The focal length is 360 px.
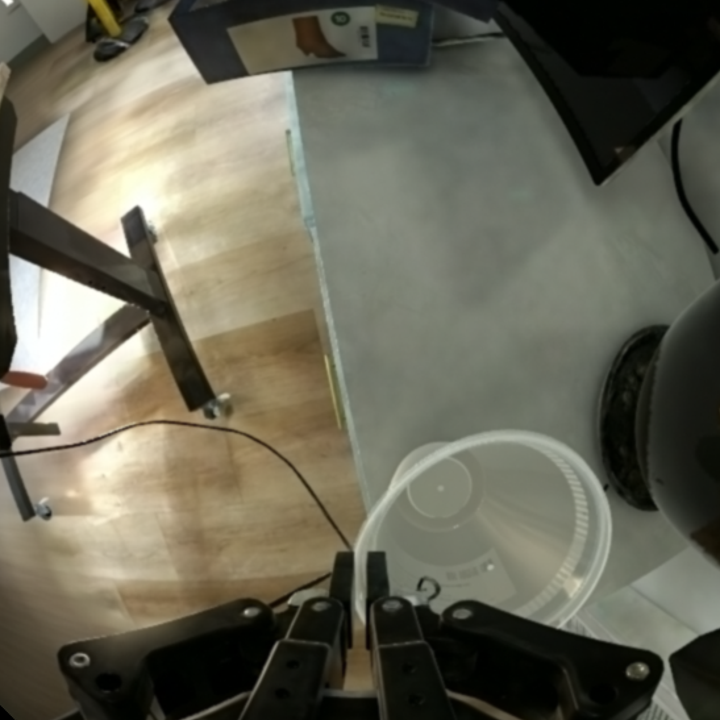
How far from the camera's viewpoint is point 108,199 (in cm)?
98.0

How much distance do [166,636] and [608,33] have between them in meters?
0.418

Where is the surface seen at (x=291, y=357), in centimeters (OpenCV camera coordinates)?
(-17.5, -0.6, 90.2)

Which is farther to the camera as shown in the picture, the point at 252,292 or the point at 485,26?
the point at 252,292

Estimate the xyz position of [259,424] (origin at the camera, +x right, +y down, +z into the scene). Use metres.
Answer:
(-0.258, 0.167, 0.890)

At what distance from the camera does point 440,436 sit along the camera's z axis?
10.70 inches

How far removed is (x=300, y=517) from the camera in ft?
2.836

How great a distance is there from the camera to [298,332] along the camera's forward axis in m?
0.907

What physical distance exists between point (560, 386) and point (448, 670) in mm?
258

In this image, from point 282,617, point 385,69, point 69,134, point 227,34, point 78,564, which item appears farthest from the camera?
point 69,134

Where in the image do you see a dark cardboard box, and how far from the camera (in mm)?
(277, 29), 247 mm

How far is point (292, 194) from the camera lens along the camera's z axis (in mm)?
943

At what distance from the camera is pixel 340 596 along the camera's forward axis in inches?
3.55

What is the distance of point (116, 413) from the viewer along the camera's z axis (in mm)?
909

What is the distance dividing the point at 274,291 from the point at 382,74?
67.5 centimetres

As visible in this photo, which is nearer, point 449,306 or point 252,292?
point 449,306

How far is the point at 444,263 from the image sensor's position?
284 mm

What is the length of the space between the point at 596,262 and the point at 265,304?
2.619 ft
